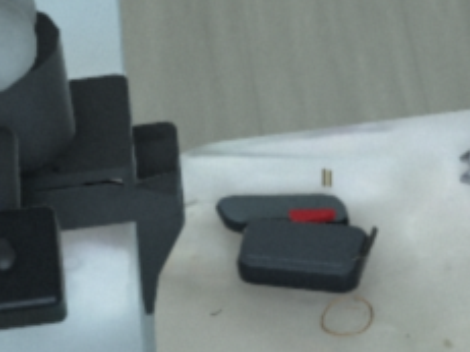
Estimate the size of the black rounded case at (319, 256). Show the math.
Actual size ≈ 6.7 cm
Endpoints: (238, 251), (367, 260)
Apparent size = √((367 − 238)² + (260 − 251)²) = 129 px
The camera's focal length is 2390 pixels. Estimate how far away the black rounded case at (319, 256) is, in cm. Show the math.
Depth = focal length × actual size ÷ apparent size = 2390 × 6.7 ÷ 129 = 124.1 cm
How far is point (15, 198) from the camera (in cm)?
92.1
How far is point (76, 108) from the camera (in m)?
0.99
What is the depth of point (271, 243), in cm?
123.5
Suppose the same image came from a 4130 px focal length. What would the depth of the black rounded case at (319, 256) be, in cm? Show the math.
Depth = focal length × actual size ÷ apparent size = 4130 × 6.7 ÷ 129 = 214.5 cm
